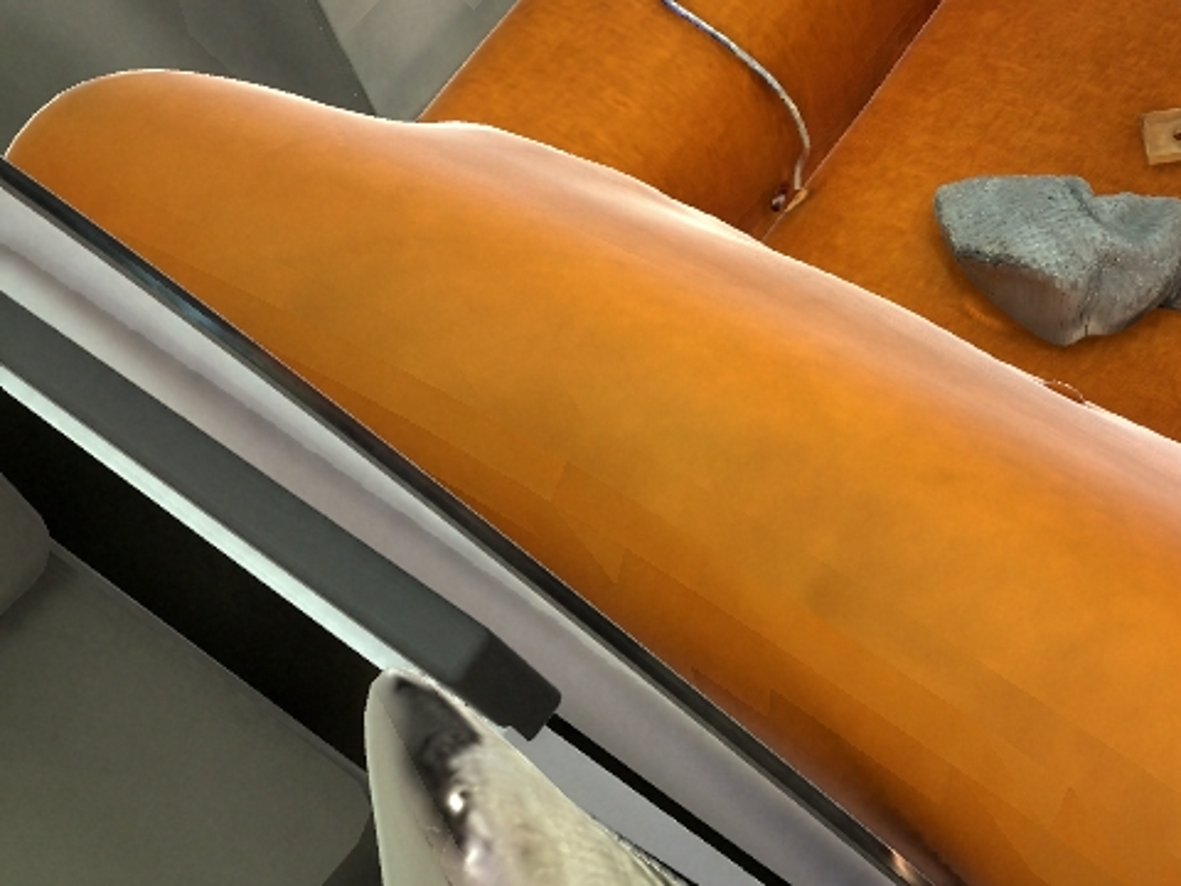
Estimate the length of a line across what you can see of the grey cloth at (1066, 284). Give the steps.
Physical size ~ 10.8 cm
Edge pixels: (1066, 177), (1066, 343)
Size in pixels = 343 - 177 = 166 px
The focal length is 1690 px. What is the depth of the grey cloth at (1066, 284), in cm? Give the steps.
Distance = focal length * physical size / size in pixels = 1690 * 10.8 / 166 = 110.0 cm
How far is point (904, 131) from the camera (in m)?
1.25
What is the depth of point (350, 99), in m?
1.23
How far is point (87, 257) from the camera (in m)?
0.60
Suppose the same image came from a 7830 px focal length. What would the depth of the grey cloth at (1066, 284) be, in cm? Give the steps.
Distance = focal length * physical size / size in pixels = 7830 * 10.8 / 166 = 509.4 cm
